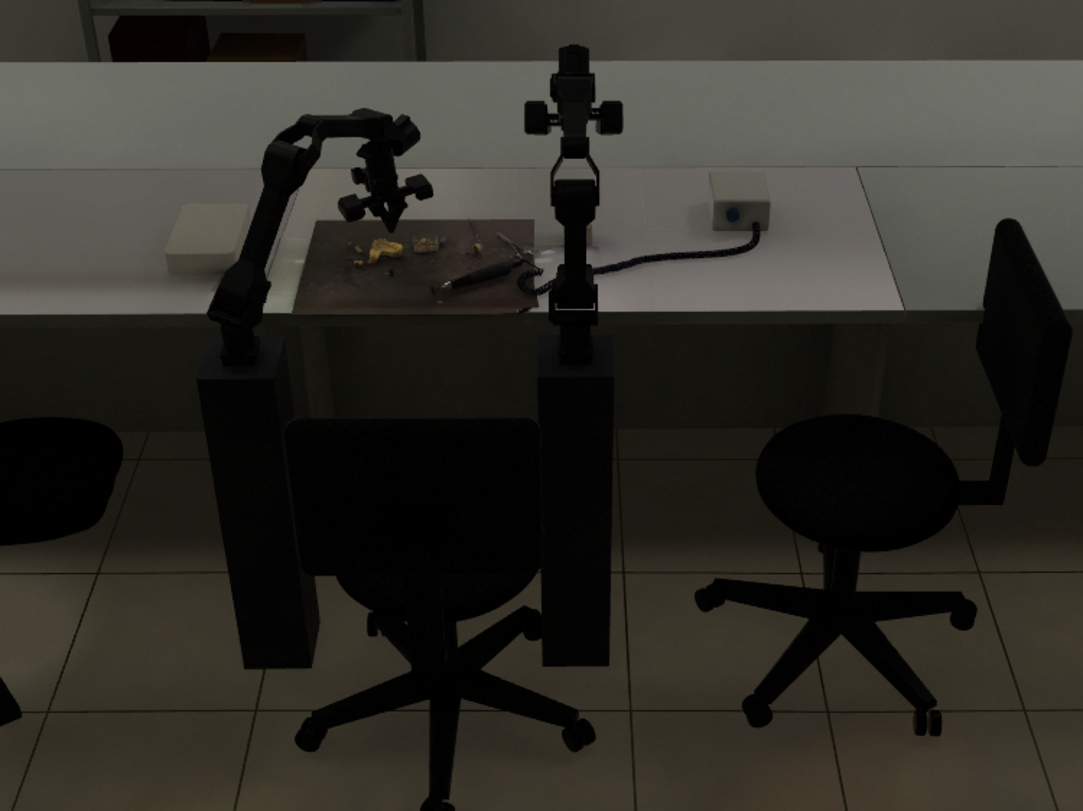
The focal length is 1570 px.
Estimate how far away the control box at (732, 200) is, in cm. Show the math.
Real size: about 14.0 cm
Edges: (707, 200), (770, 200)
Size in pixels = 770 - 707 = 63 px
Distance from the camera = focal length * real size / size in pixels = 1570 * 14.0 / 63 = 348.9 cm
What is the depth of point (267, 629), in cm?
320.3
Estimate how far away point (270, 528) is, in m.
3.054
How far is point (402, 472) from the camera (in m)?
2.453
